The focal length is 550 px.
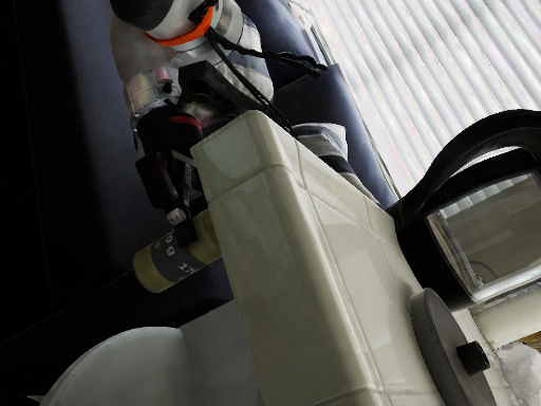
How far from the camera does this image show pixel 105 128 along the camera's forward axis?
1.173 meters

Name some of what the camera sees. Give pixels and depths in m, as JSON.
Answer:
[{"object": "yellow cylindrical container", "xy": [172, 260], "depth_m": 0.610}]

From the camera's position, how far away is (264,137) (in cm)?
38.6

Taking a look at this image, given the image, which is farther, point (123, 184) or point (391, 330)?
point (123, 184)

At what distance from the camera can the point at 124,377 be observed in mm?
616

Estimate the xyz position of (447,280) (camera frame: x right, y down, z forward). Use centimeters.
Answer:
(19.5, 8.6, 60.6)

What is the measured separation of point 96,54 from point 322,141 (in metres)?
0.570

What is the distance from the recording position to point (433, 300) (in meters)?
0.532

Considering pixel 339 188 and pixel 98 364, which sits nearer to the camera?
pixel 339 188

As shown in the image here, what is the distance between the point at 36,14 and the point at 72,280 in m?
0.668

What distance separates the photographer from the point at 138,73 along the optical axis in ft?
2.190

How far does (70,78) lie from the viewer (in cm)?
116.2

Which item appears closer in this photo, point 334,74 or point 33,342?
point 33,342

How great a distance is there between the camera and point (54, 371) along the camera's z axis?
1.008 m

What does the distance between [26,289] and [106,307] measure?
0.264m

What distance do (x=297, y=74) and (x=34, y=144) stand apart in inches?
34.95

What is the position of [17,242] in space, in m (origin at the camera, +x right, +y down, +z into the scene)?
(-0.548, 0.086, 1.190)

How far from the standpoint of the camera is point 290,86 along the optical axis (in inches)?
67.71
